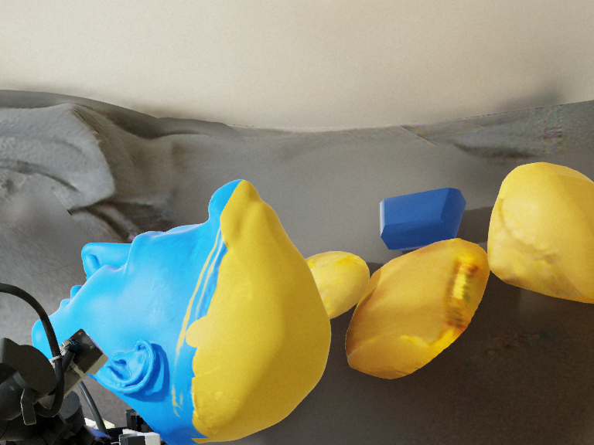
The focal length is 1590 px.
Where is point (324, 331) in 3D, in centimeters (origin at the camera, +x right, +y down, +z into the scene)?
(3.6, 14.2, 206.1)

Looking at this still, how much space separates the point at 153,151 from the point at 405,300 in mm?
488

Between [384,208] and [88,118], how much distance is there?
19.34 inches

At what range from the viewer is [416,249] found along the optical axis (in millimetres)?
2520

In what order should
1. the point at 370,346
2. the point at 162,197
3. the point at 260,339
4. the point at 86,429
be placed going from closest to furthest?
1. the point at 86,429
2. the point at 260,339
3. the point at 370,346
4. the point at 162,197

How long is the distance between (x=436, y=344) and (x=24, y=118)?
0.731m

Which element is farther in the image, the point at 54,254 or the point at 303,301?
the point at 54,254

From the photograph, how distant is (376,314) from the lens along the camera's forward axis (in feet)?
7.892

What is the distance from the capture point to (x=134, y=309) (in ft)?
6.730

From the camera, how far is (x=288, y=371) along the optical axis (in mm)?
2030

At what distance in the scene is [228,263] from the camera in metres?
2.031

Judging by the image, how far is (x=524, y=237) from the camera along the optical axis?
8.000 ft

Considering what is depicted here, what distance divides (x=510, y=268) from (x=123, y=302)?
675 millimetres

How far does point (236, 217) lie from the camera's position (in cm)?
206.8

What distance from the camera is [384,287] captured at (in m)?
2.454

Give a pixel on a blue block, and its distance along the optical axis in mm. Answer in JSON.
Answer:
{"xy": [402, 220], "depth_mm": 2523}

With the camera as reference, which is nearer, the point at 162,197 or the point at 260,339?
the point at 260,339

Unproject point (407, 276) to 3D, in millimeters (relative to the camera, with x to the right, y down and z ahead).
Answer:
(171, 83, 2455)
